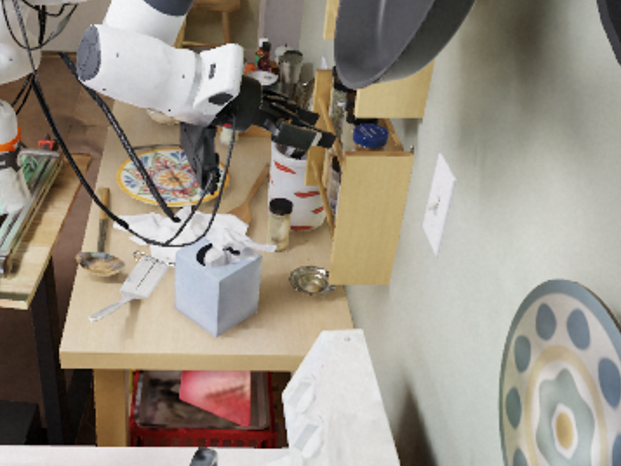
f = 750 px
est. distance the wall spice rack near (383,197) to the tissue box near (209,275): 1.1ft
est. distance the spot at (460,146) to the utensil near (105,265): 2.5ft
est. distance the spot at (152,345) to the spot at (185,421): 1.6ft
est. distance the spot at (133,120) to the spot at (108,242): 1.9ft
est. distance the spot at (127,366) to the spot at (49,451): 0.8ft
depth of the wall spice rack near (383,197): 3.7ft
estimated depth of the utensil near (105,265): 4.6ft
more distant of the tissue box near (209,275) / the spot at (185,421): the spot at (185,421)
